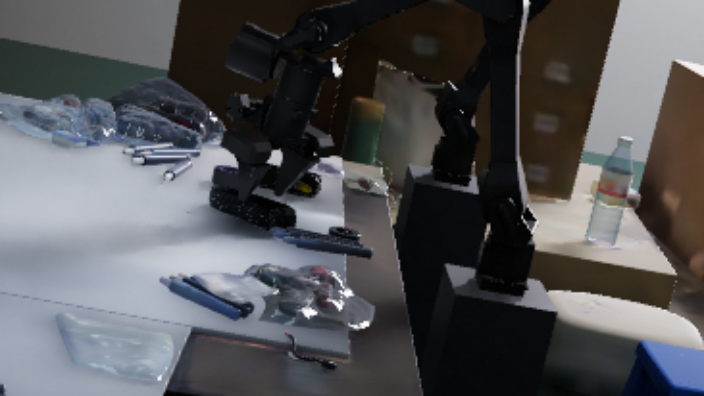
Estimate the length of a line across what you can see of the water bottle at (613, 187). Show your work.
Actual size ~ 22.9 cm
Endpoints: (599, 245), (626, 136)
Size in pixels = sqrt((626 - 599)**2 + (245 - 136)**2) = 112 px
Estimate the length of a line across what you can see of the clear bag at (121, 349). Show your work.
Actual size ~ 11.1 cm
Endpoints: (61, 338), (170, 359)
Size in pixels = sqrt((170 - 61)**2 + (359 - 338)**2) = 111 px
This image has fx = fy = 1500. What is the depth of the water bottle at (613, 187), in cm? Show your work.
Distance = focal length * actual size / size in pixels = 1500 * 22.9 / 112 = 306.7 cm
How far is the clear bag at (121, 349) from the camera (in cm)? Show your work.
Distance = focal length * actual size / size in pixels = 1500 * 11.1 / 111 = 150.0 cm
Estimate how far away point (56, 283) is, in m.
1.682
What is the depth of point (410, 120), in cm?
315.7
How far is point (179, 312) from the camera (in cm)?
167.7
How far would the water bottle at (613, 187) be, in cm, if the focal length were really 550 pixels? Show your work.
Distance = focal length * actual size / size in pixels = 550 * 22.9 / 112 = 112.5 cm
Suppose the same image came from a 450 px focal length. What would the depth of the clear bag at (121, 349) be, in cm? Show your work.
Distance = focal length * actual size / size in pixels = 450 * 11.1 / 111 = 45.0 cm
